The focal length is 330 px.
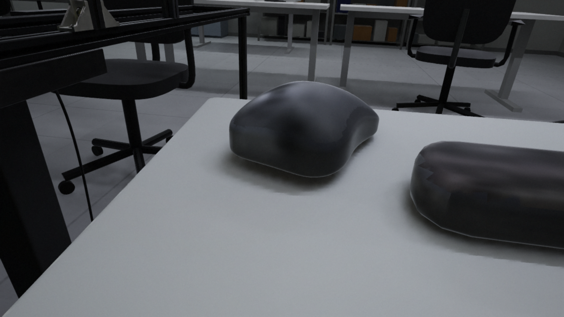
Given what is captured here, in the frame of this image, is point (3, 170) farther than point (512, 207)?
Yes

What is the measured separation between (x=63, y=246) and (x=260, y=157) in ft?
1.212

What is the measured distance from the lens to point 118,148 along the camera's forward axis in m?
1.579

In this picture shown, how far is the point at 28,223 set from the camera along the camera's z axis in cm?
35.0

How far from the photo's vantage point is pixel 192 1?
1.446 m

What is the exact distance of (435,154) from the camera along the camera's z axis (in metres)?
0.140

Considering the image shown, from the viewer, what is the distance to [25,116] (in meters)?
0.332

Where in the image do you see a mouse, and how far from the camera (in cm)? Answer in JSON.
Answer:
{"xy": [283, 135], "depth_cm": 14.8}

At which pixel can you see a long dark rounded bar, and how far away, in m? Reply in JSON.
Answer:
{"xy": [498, 191], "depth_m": 0.116}

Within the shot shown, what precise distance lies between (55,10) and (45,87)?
1360mm

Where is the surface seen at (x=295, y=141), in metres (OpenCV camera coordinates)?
(0.006, -0.008, 0.146)

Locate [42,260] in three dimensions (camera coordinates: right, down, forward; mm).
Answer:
(-271, 116, 372)

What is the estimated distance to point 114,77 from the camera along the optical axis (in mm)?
1260

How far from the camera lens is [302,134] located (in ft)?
0.479

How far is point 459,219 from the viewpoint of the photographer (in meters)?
0.120

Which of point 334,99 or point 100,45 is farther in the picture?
point 100,45

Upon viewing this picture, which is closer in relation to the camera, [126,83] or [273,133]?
[273,133]

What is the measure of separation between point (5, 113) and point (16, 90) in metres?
0.059

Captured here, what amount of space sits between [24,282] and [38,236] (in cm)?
7.1
